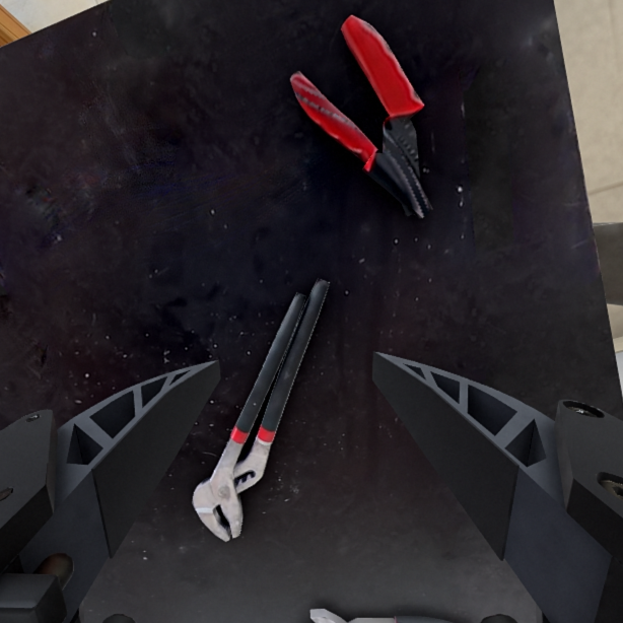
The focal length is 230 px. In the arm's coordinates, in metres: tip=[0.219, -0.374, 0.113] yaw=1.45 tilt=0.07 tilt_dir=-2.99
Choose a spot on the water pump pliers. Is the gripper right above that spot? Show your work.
Water pump pliers: at (225, 486)
Going straight down, the gripper lands at: (293, 330)
Error right in the picture ≈ -0.065 m
Error up in the picture ≈ -0.140 m
Picture right, in the arm's axes = (cos(yaw), sin(yaw)) = (cos(1.45), sin(1.45)) = (0.121, 0.993)
Picture up, in the arm's axes = (-sin(yaw), cos(yaw)) = (-0.993, 0.121)
Move = error right · picture right + error up · picture up = -0.065 · (0.121, 0.993) + (-0.140) · (-0.993, 0.121) = (0.131, -0.081) m
Goal = tip + move = (0.219, -0.374) + (0.131, -0.081) = (0.350, -0.455) m
Distance to move = √(0.131² + (-0.081)²) = 0.154 m
Lined up (within 0.02 m)? 0.154 ≥ 0.02, so no
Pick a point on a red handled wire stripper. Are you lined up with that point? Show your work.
Red handled wire stripper: at (398, 140)
Going straight down, the gripper lands at: (293, 330)
Error right in the picture ≈ 0.079 m
Error up in the picture ≈ 0.138 m
Picture right, in the arm's axes = (cos(yaw), sin(yaw)) = (cos(1.45), sin(1.45)) = (0.121, 0.993)
Picture up, in the arm's axes = (-sin(yaw), cos(yaw)) = (-0.993, 0.121)
Move = error right · picture right + error up · picture up = 0.079 · (0.121, 0.993) + 0.138 · (-0.993, 0.121) = (-0.127, 0.095) m
Goal = tip + move = (0.219, -0.374) + (-0.127, 0.095) = (0.092, -0.279) m
Distance to move = √((-0.127)² + 0.095²) = 0.159 m
Lined up (within 0.02 m)? 0.159 ≥ 0.02, so no
